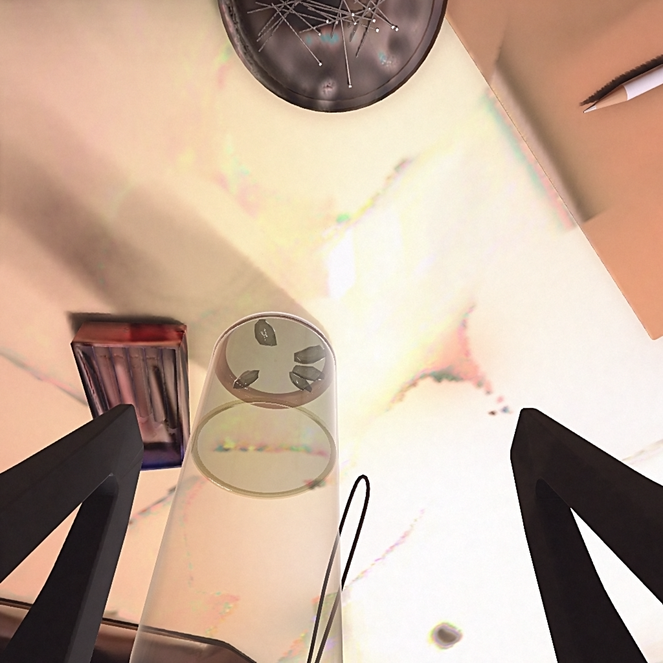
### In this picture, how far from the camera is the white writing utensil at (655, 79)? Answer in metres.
0.228 m.

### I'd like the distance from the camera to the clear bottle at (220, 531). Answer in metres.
0.194 m.

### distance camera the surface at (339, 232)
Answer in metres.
0.281 m.

